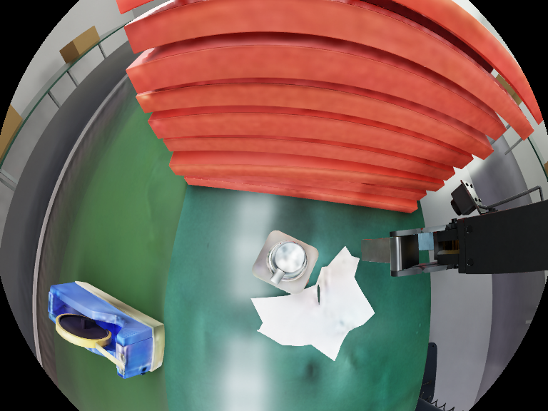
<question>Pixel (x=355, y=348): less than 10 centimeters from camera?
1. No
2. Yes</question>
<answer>1</answer>
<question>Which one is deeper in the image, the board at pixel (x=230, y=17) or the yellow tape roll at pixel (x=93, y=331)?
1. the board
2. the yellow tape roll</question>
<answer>2</answer>
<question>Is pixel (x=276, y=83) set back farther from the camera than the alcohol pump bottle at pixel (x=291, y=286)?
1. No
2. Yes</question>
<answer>1</answer>
